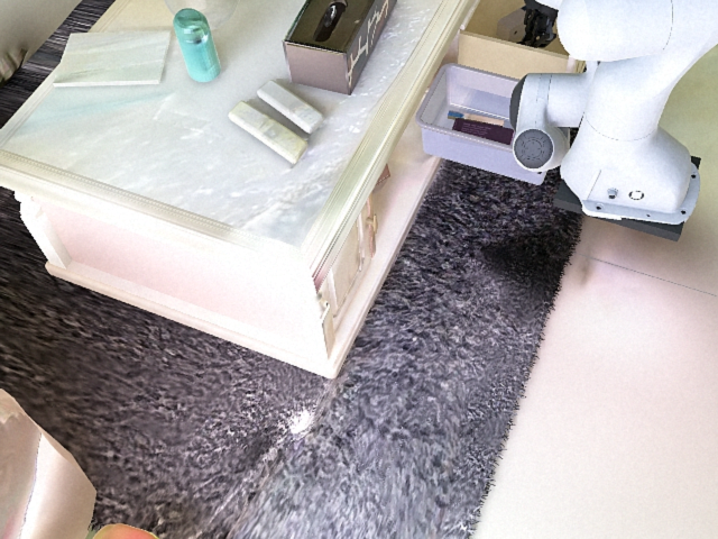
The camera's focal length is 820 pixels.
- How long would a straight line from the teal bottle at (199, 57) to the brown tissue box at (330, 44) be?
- about 25cm
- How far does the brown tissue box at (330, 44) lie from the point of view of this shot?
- about 145cm
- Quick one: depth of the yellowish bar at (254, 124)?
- about 147cm
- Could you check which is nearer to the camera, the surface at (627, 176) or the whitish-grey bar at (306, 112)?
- the surface at (627, 176)
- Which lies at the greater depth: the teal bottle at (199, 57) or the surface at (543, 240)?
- the surface at (543, 240)
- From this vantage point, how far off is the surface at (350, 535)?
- about 149cm
